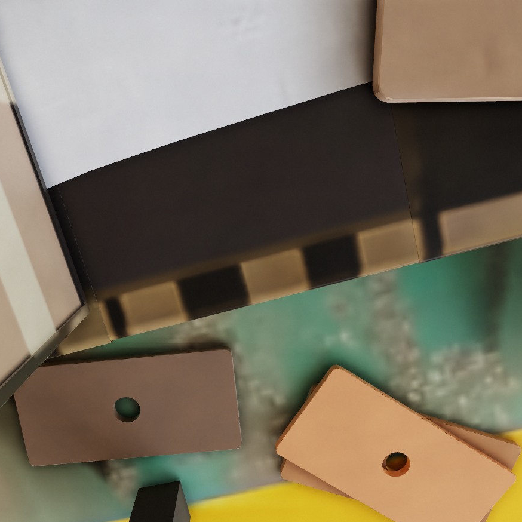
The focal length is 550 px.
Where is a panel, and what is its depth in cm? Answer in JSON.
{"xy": [355, 423], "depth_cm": 49.4}
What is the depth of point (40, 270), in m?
0.188
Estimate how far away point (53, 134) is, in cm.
20.8
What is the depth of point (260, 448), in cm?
52.4
